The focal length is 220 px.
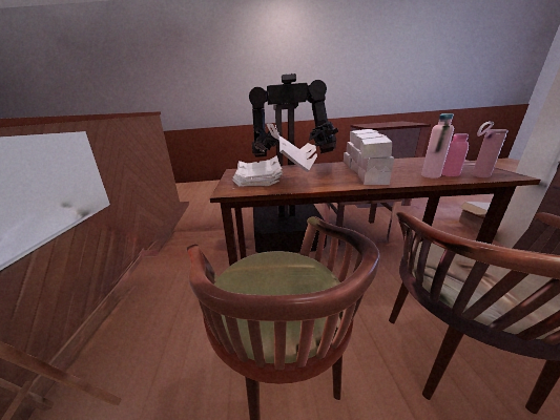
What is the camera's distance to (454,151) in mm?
1241

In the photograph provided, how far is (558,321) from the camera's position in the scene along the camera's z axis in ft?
2.17

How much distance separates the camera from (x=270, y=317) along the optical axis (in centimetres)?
47.3

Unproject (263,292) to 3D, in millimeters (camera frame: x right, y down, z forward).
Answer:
(-68, 311, 840)

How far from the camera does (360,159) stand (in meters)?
1.26

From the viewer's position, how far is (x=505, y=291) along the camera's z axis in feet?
2.24

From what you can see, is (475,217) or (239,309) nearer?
(239,309)

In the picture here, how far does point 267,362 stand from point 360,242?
0.45 m

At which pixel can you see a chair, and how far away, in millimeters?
[453,277], 918 millimeters

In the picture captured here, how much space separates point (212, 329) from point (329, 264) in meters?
0.54

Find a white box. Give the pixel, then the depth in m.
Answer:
(373,167), 1.168 m

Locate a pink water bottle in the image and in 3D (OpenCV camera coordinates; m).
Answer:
(439, 147), at (0.789, -0.313, 1.208)

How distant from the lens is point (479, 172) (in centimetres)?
125.2

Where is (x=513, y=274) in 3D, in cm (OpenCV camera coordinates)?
(60.7, 17.0, 65.4)

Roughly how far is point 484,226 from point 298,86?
4.514ft

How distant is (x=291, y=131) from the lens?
173.0 cm

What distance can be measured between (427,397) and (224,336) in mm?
966

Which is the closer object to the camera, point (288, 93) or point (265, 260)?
point (265, 260)

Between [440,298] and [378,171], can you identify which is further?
[378,171]

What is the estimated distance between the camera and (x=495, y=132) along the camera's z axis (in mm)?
1166

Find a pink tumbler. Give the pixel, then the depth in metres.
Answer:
(488,156), 1.211 metres
